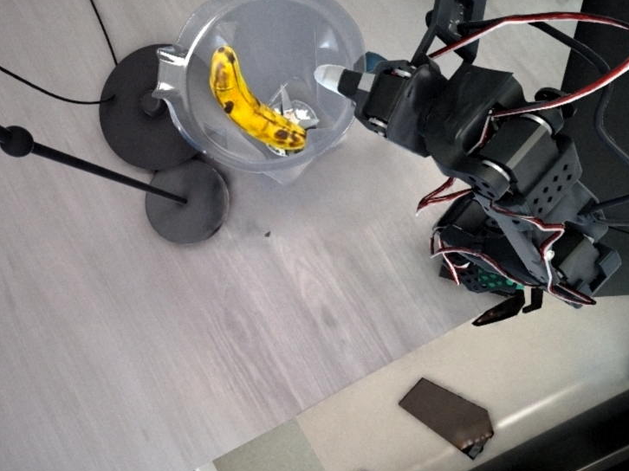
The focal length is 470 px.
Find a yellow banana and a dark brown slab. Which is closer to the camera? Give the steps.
Yellow banana: at (244, 110), depth ≈ 51.8 cm
Dark brown slab: at (470, 422), depth ≈ 124.9 cm
Compare the depths: 51.8 < 124.9
Closer to the camera: yellow banana
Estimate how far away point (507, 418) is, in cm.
124.7
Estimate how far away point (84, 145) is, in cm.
68.2
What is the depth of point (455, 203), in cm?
47.6
